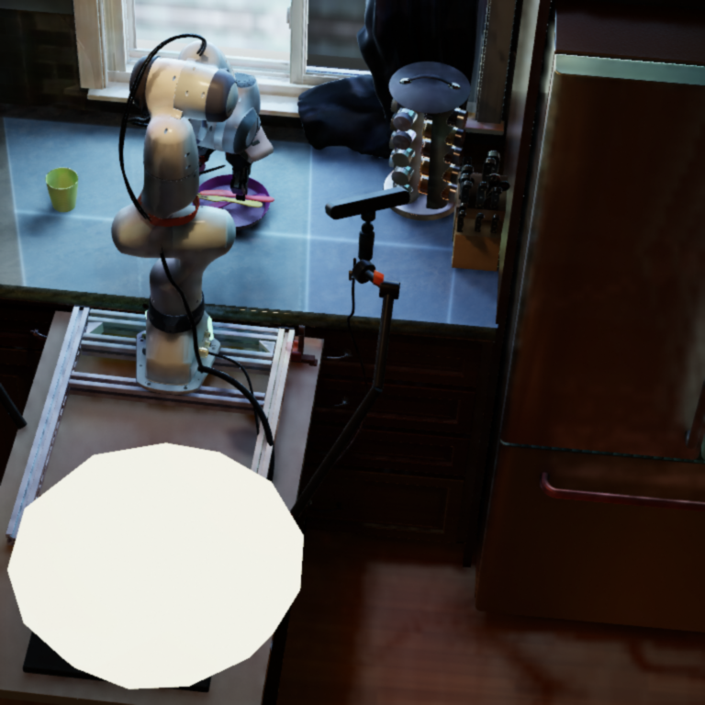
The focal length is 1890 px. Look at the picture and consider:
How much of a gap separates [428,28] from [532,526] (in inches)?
46.79

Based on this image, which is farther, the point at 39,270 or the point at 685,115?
the point at 39,270

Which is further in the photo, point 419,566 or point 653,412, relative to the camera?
point 419,566

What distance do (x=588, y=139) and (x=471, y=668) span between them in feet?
5.368

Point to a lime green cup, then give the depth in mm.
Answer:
(62, 193), 4390 mm

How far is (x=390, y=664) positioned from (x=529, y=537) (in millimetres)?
510

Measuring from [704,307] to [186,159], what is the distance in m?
1.104

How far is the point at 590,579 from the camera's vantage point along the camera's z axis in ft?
15.122

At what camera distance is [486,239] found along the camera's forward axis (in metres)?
4.288

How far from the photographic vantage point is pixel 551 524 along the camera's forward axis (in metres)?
4.466

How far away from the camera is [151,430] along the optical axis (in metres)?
4.060

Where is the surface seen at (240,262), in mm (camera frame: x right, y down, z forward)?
(-259, -208, 4358)

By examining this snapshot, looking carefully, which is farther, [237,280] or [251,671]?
[237,280]

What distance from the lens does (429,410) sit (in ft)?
14.650

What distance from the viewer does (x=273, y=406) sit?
160.83 inches

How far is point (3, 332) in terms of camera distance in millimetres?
4404

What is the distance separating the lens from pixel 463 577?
490.1 cm

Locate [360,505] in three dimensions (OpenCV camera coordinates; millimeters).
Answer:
(20, 384, 4748)
